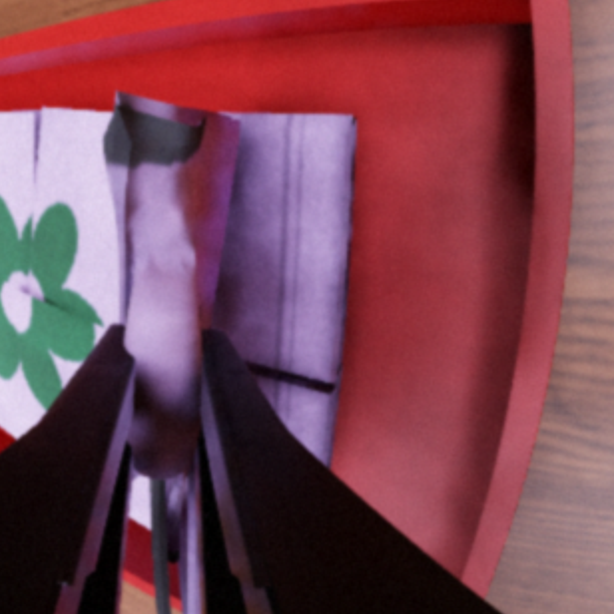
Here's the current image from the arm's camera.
Q1. Which object, the spot at <373, 345> or the spot at <32, 10>, has more distance to the camera? Reply in plain English.
A1. My answer is the spot at <32, 10>.

Q2. Between the spot at <62, 411> and the spot at <579, 357>, what's closest to the camera? Reply in plain English.
A2. The spot at <62, 411>, by the look of it.

Q3. How far away does the spot at <226, 290> sit from the point where this was shot, in meters? Reply in plain English.
A3. 0.174 meters.

Q4. Estimate the distance that separates the spot at <579, 357> and the spot at <477, 493>. Report lengths in meters. Reply in plain English.
A4. Roughly 0.053 meters.

